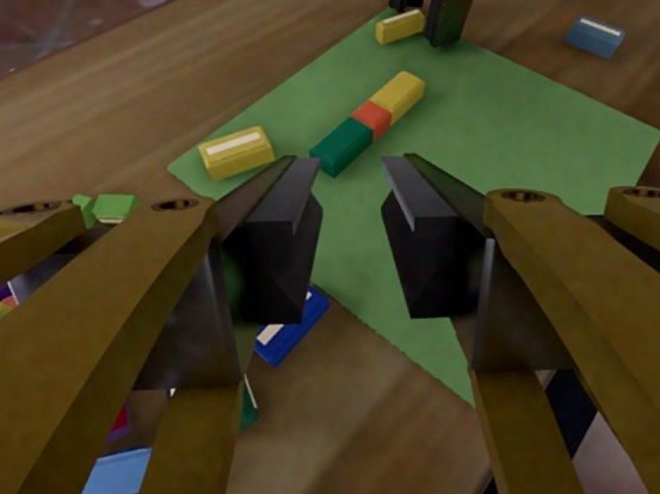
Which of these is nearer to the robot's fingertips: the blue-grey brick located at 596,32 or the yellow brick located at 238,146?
the yellow brick

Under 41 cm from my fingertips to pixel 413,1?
yes

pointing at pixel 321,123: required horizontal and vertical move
left 1.5 cm; up 1.4 cm

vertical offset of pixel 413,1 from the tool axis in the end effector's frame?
up 8.8 cm

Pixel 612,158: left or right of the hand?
right

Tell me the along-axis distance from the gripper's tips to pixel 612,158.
7.2 cm

